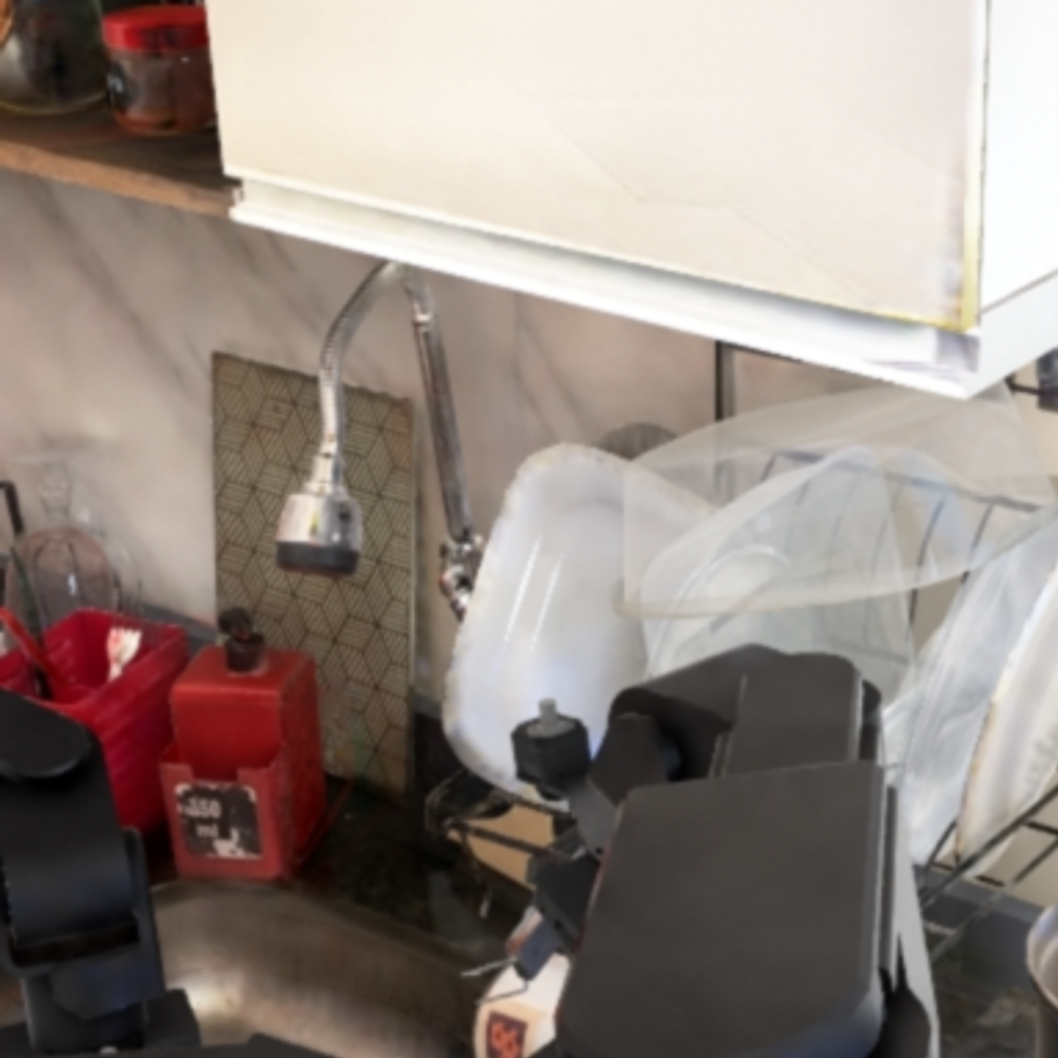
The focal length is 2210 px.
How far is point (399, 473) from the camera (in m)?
1.54
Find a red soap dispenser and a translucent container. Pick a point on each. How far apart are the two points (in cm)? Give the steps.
Red soap dispenser: pixel (249, 755), depth ≈ 150.5 cm
Translucent container: pixel (954, 493), depth ≈ 106.0 cm
Gap across the image ≈ 46.4 cm
Depth gap = 150.5 − 106.0 = 44.5 cm
Distance = √(gap across the image² + depth gap²) = √(46.4² + 44.5²) = 64.3 cm
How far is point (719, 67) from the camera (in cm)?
87.6
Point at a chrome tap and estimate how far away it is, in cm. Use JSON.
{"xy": [321, 512], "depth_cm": 129.7}
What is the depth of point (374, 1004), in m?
1.50
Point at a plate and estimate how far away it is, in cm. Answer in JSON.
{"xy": [1037, 730], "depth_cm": 110.3}
